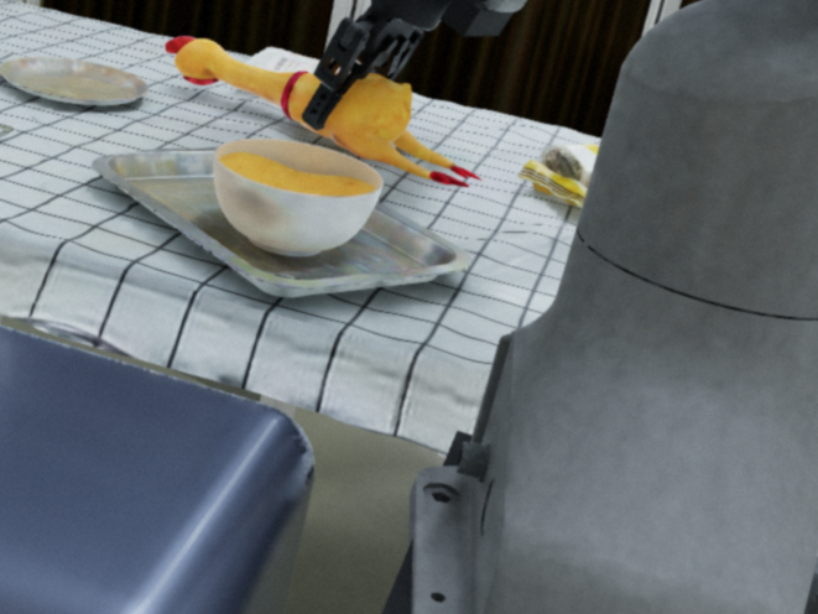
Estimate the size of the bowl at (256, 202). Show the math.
Real size ≈ 10.3 cm
Opposite edges: (215, 185), (371, 211)
Size in pixels = sqrt((371 - 215)^2 + (211 - 185)^2) = 158 px
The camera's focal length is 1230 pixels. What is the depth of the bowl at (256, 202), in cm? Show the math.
Distance = focal length * real size / size in pixels = 1230 * 10.3 / 158 = 80.2 cm
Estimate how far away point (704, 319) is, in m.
0.439
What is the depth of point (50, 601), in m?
0.407
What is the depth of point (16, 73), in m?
1.126
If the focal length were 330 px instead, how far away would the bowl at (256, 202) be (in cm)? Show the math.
Distance = focal length * real size / size in pixels = 330 * 10.3 / 158 = 21.5 cm
